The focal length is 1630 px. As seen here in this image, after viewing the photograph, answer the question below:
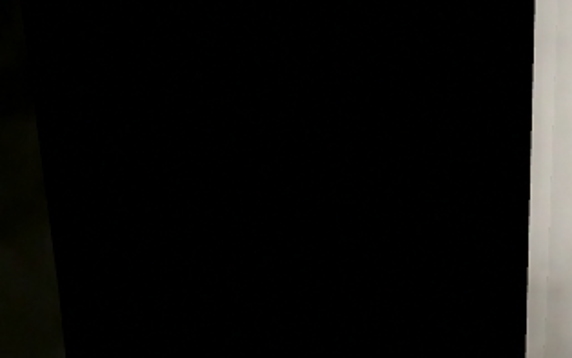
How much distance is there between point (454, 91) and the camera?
0.161ft

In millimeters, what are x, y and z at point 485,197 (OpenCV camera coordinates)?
(6, 1, 51)

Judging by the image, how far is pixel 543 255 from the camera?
0.175 feet

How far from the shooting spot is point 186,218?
0.055m

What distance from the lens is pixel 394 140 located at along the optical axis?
0.051 m

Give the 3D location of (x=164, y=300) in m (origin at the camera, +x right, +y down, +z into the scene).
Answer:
(-0.004, 0.004, 0.057)

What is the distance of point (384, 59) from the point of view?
0.162 ft

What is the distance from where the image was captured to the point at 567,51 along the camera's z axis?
0.052m

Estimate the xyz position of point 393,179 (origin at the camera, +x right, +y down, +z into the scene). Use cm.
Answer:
(0.3, 0.0, 5.2)

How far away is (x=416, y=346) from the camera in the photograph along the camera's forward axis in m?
0.055

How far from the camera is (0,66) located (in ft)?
0.459

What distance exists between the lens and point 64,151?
0.056m
